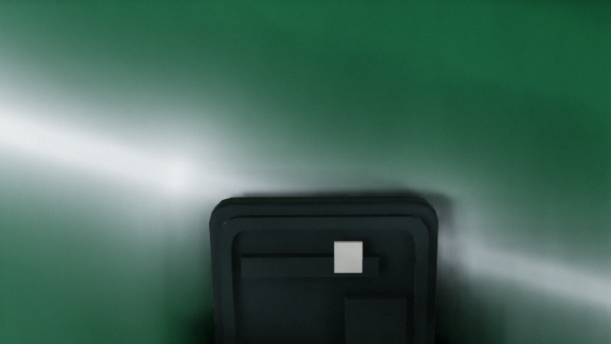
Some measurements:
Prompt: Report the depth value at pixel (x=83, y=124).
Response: About 11 centimetres.

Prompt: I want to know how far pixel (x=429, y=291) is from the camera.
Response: About 11 centimetres.

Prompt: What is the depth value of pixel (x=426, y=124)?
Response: About 10 centimetres.

